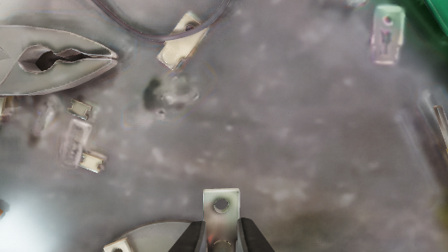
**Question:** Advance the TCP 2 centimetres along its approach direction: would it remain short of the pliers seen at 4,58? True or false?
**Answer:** true

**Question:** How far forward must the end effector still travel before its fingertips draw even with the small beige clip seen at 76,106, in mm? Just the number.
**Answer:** 41

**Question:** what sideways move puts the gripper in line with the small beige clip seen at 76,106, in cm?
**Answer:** 7.1 to the left

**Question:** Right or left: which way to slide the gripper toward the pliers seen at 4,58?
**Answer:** left

